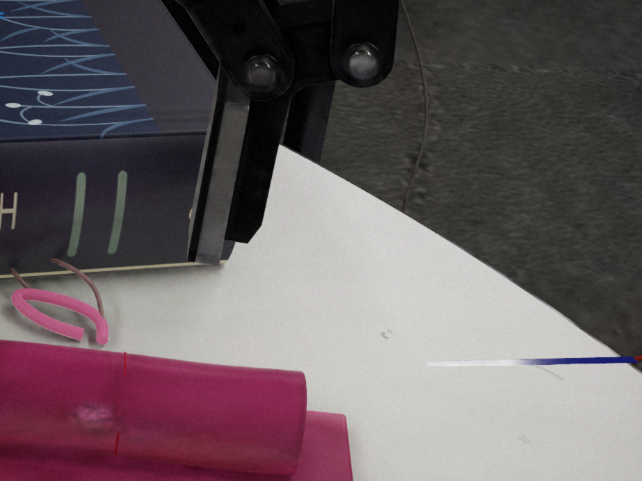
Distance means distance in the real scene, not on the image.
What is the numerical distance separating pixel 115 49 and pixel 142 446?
152 mm

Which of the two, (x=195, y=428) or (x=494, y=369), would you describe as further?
(x=494, y=369)

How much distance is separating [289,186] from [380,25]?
0.269 m

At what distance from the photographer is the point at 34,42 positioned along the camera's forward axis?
1.885 ft

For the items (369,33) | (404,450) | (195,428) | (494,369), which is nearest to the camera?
(369,33)

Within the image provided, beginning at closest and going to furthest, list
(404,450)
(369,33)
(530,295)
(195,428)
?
(369,33)
(195,428)
(404,450)
(530,295)

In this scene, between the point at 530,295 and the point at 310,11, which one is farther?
the point at 530,295

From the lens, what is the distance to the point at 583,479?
20.45 inches

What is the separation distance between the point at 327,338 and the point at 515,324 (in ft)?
0.201

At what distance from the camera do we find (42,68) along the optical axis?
0.562m

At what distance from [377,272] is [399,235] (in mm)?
25

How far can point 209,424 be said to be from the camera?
475mm

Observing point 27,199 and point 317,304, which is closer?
point 27,199

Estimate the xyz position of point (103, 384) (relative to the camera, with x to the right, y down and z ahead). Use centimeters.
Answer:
(-5.3, 3.5, 47.2)

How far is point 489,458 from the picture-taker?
0.520m

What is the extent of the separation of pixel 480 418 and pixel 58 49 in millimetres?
167

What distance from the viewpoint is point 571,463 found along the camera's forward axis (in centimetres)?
52.5

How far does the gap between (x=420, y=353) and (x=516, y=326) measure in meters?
0.037

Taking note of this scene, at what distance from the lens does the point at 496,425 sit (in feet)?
1.750

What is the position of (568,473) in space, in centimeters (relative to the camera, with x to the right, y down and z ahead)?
(6.7, 6.3, 52.1)

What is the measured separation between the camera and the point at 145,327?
1.786 ft

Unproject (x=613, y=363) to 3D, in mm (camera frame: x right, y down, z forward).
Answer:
(86, 36, 569)

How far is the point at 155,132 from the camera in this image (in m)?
0.541
